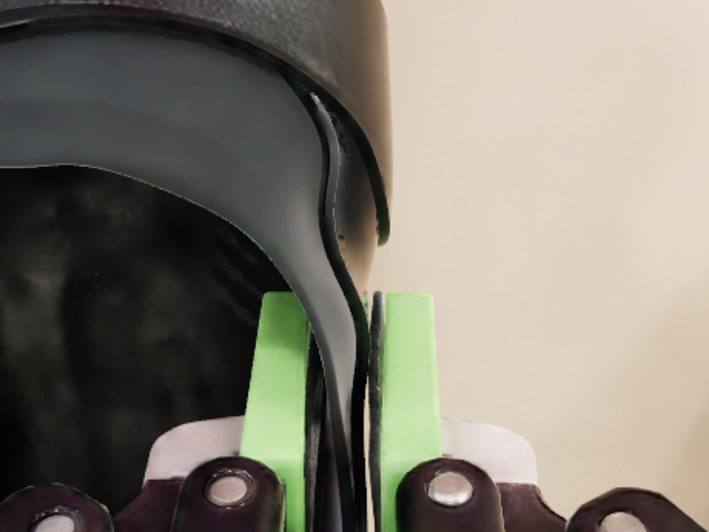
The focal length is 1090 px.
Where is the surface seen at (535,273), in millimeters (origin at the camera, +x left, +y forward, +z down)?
(-43, 256, 2)

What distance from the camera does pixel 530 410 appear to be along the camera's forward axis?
10.52 inches

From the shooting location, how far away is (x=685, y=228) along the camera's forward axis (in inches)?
10.13

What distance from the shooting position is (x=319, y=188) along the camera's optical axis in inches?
5.08

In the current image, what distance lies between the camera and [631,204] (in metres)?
0.254

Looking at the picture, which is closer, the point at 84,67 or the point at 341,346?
the point at 84,67

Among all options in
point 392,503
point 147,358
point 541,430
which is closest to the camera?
point 392,503

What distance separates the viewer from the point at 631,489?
121 mm

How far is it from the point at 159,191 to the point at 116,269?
1.5cm

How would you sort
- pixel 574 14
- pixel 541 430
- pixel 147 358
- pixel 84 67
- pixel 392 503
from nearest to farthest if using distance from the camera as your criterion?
1. pixel 84 67
2. pixel 392 503
3. pixel 147 358
4. pixel 574 14
5. pixel 541 430

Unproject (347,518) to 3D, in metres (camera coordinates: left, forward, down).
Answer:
(0.001, 0.139, 0.032)

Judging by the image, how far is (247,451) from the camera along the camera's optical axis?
13.1 centimetres

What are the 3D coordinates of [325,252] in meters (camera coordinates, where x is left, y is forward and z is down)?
(0.003, 0.133, -0.002)

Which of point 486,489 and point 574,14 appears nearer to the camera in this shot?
point 486,489

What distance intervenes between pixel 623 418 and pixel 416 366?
14.2 centimetres

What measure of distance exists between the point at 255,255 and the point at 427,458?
2.35 inches

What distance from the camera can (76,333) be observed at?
7.40 inches

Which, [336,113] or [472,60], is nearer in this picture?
[336,113]

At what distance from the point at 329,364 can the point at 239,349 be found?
0.059 meters

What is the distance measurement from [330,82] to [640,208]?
148 mm

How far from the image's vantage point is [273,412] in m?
0.137

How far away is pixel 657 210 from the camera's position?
0.255m

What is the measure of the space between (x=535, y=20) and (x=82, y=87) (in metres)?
0.150
